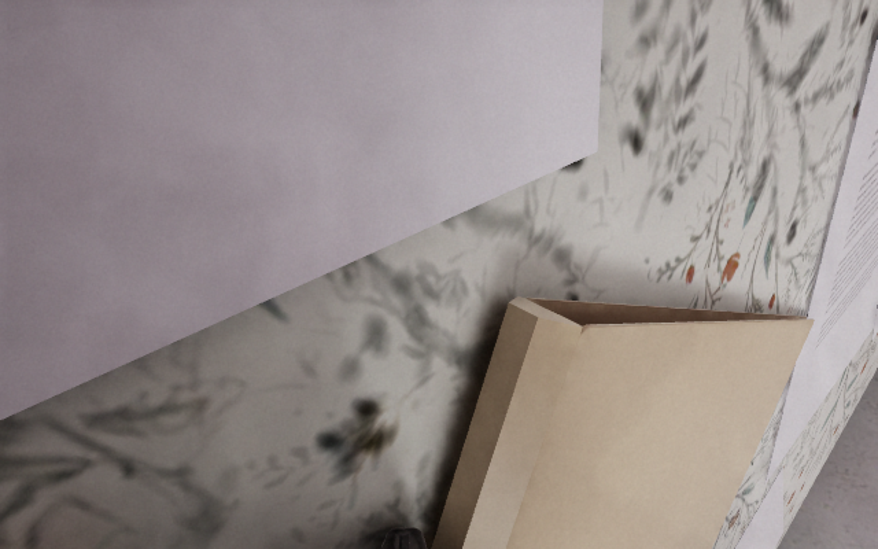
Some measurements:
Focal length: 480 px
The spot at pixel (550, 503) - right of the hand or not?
yes

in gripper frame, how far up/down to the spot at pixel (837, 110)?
It's 7.6 centimetres up in the gripper's frame.

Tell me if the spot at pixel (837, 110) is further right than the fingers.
yes

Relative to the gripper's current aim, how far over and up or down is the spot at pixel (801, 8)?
Roughly 10.9 centimetres right and 10.5 centimetres up.

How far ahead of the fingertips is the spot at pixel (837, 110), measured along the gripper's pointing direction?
Still 11.5 centimetres.

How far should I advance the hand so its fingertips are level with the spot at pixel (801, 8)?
Around 7.9 centimetres forward.

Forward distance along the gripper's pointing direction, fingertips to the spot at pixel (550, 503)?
It's 0.6 centimetres.

